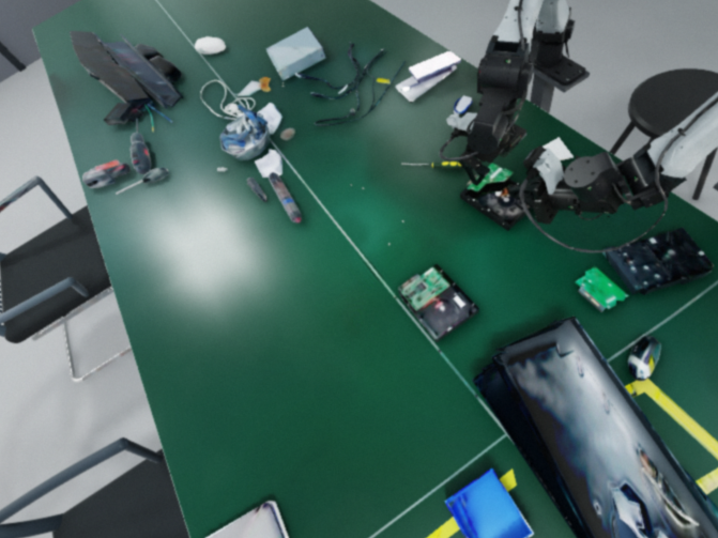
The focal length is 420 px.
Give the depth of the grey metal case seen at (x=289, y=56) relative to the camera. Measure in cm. 138.8
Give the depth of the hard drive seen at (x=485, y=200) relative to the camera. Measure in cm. 96.9
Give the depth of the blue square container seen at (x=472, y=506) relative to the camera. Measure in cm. 71.1
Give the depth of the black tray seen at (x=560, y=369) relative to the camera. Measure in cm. 71.3
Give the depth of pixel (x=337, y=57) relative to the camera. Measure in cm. 139.1
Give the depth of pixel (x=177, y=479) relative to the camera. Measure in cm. 85.2
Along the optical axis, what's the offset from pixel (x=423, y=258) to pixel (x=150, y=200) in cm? 31.2
